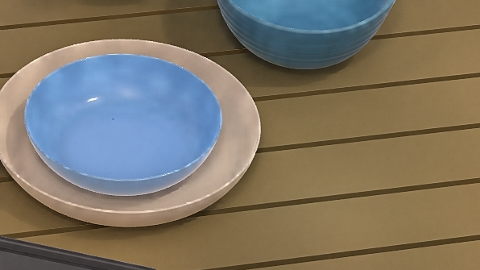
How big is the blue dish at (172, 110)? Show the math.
Real size ~ 13.4 cm
Opposite edges: (25, 124), (222, 124)
Apparent size = 222 - 25 = 197 px
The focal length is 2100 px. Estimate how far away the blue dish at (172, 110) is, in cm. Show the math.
Distance from the camera = focal length * real size / apparent size = 2100 * 13.4 / 197 = 142.8 cm
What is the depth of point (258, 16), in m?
1.563
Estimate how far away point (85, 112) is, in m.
1.469
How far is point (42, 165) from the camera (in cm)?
142.9
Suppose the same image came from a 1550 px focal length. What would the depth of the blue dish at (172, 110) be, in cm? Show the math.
Distance from the camera = focal length * real size / apparent size = 1550 * 13.4 / 197 = 105.4 cm
